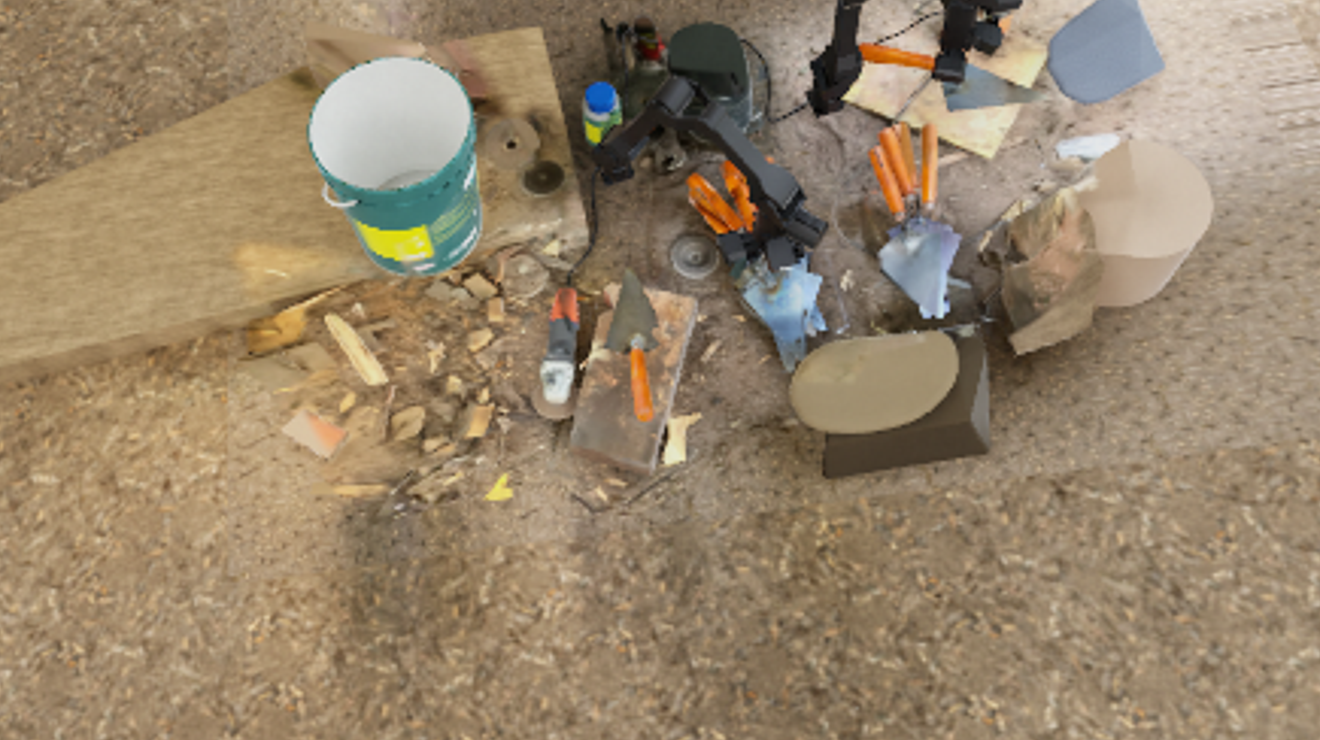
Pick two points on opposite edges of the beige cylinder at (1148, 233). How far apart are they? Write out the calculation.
Physical size ≈ 27.2 cm
Edge pixels: (1125, 143), (1162, 284)
Size in pixels = sqrt((1162 - 1125)^2 + (284 - 143)^2) = 146 px
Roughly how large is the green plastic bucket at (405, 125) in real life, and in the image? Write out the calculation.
Physical size ≈ 42.5 cm
Edge pixels: (385, 57), (402, 275)
Size in pixels = sqrt((402 - 385)^2 + (275 - 57)^2) = 219 px
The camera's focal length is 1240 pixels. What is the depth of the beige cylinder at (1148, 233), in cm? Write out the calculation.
Distance = focal length * physical size / size in pixels = 1240 * 27.2 / 146 = 231.0 cm
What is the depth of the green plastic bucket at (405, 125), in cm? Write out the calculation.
Distance = focal length * physical size / size in pixels = 1240 * 42.5 / 219 = 240.6 cm
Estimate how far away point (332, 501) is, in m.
2.424
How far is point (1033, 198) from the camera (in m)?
2.518
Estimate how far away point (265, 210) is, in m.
2.612
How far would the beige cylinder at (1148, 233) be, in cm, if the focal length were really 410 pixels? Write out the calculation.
Distance = focal length * physical size / size in pixels = 410 * 27.2 / 146 = 76.4 cm
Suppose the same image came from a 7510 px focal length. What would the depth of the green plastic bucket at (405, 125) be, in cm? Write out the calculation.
Distance = focal length * physical size / size in pixels = 7510 * 42.5 / 219 = 1457.4 cm
